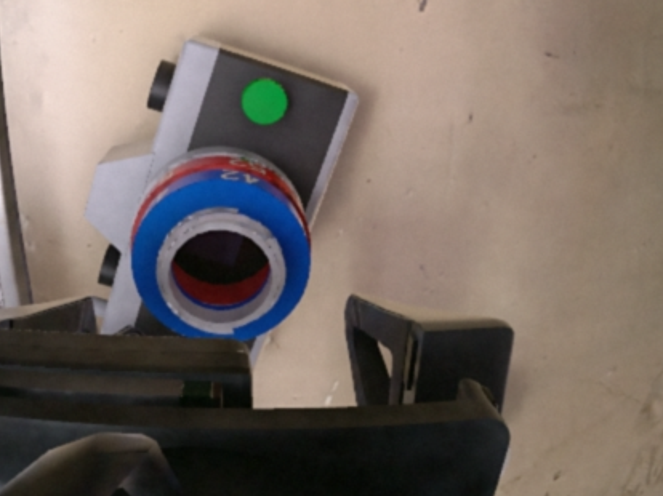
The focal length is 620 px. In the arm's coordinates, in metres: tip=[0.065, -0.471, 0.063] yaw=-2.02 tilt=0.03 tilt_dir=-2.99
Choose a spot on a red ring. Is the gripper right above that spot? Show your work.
Red ring: at (196, 164)
Where the gripper would land: (222, 251)
Gap right in the picture ≈ -0.008 m
Gap up in the picture ≈ 0.042 m
Picture right, in the arm's axes = (cos(yaw), sin(yaw)) = (cos(-2.02), sin(-2.02)) = (-0.434, -0.901)
Picture up, in the arm's axes = (-sin(yaw), cos(yaw)) = (0.901, -0.434)
Move = gap right × picture right + gap up × picture up = -0.008 × (-0.434, -0.901) + 0.042 × (0.901, -0.434) = (0.041, -0.011) m
Goal = tip + move = (0.065, -0.471) + (0.041, -0.011) = (0.106, -0.482) m
Distance to move = √(0.041² + (-0.011)²) = 0.042 m
Lined up (within 0.02 m)? 0.042 ≥ 0.02, so no
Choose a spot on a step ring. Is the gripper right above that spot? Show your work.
Step ring: at (173, 216)
Where the gripper would land: (222, 251)
Gap right in the picture ≈ -0.015 m
Gap up in the picture ≈ 0.028 m
Picture right, in the arm's axes = (cos(yaw), sin(yaw)) = (cos(-2.02), sin(-2.02)) = (-0.434, -0.901)
Picture up, in the arm's axes = (-sin(yaw), cos(yaw)) = (0.901, -0.434)
Move = gap right × picture right + gap up × picture up = -0.015 × (-0.434, -0.901) + 0.028 × (0.901, -0.434) = (0.032, 0.001) m
Goal = tip + move = (0.065, -0.471) + (0.032, 0.001) = (0.097, -0.470) m
Distance to move = √(0.032² + 0.001²) = 0.032 m
Lined up (within 0.02 m)? 0.032 ≥ 0.02, so no
